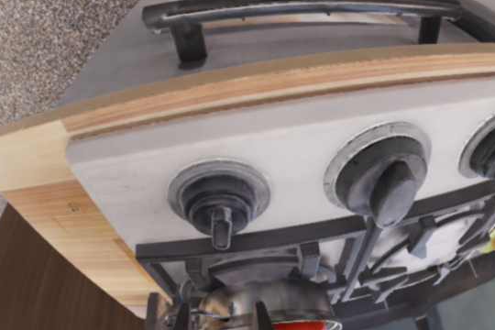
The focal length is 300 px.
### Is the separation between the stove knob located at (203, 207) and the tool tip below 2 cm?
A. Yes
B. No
B

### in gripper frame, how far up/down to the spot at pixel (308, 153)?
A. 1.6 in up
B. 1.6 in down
A

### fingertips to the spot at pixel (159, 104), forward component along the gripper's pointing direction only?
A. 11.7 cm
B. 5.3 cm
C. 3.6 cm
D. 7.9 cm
B

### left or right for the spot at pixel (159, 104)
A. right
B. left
B

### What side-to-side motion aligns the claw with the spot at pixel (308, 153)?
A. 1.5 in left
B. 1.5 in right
B

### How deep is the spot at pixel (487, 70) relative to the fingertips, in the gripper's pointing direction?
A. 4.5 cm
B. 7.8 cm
A

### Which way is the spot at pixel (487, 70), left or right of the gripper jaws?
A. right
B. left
A

